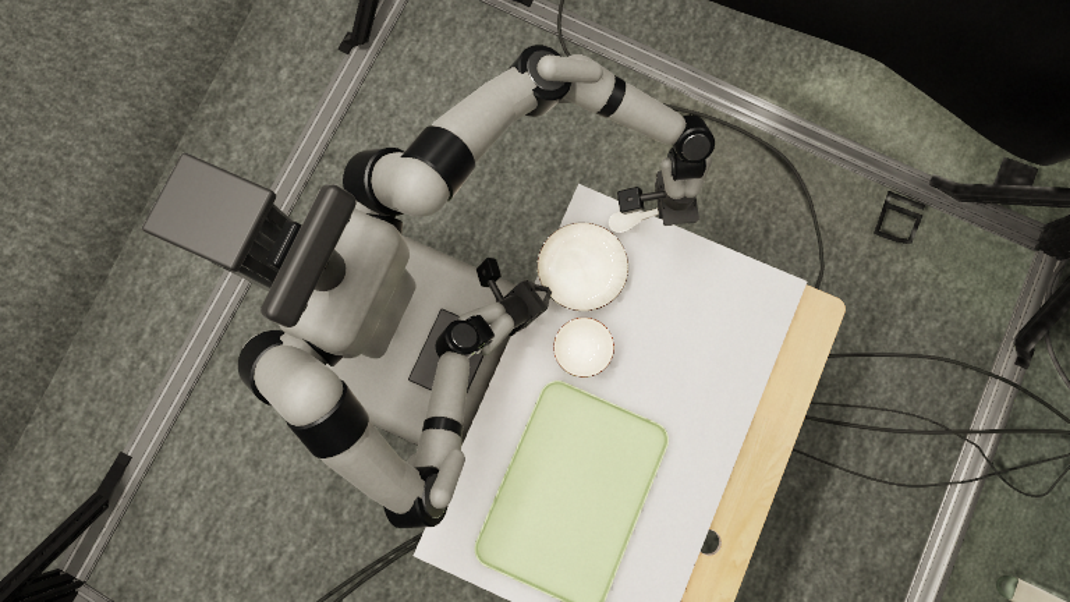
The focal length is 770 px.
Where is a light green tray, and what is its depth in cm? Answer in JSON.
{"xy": [569, 471], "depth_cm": 148.7}
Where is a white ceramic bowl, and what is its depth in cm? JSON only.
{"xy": [573, 346], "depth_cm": 151.9}
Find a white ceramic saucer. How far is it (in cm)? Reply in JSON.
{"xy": [601, 264], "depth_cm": 154.2}
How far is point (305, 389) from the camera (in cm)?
94.4
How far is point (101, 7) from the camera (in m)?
2.279
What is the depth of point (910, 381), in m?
2.139
